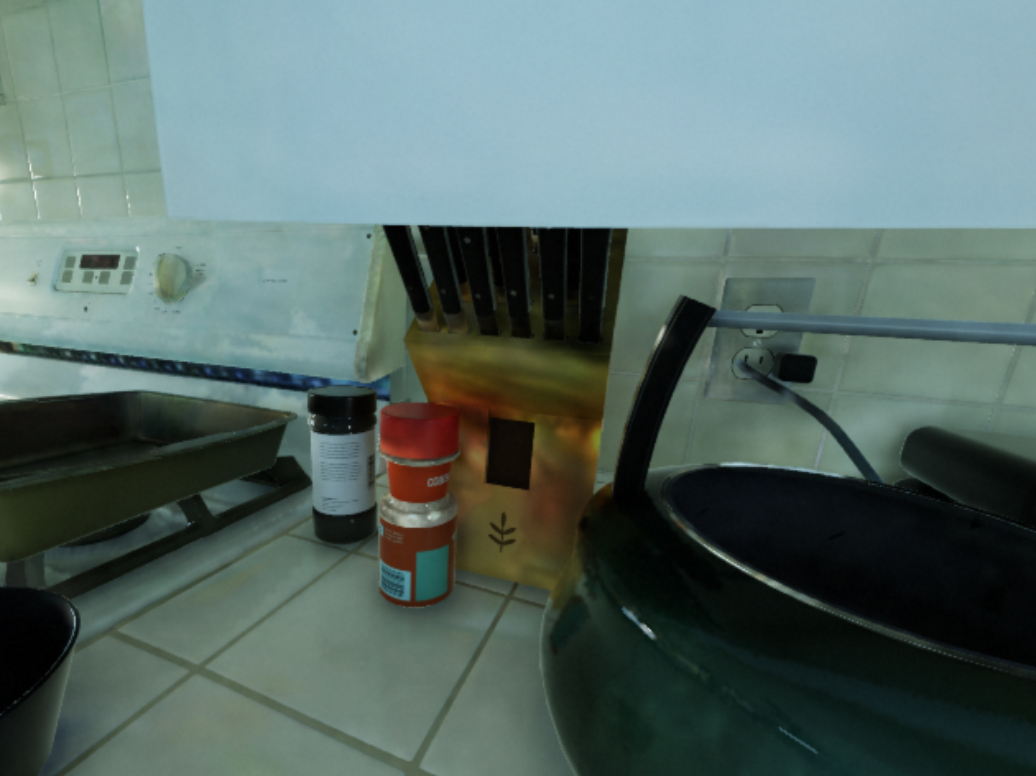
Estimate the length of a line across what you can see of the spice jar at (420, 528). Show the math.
Physical span ≈ 4.3 cm
Edge pixels: (378, 528), (456, 528)
Span in pixels = 456 − 378 = 78 px
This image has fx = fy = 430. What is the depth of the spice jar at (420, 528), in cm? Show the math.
Distance from the camera = focal length × physical span / span in pixels = 430 × 4.3 / 78 = 23.7 cm
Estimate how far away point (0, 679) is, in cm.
16.8
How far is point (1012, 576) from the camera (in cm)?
18.1
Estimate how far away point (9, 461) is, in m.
0.345
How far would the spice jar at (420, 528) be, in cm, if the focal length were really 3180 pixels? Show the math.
Distance from the camera = focal length × physical span / span in pixels = 3180 × 4.3 / 78 = 175.3 cm
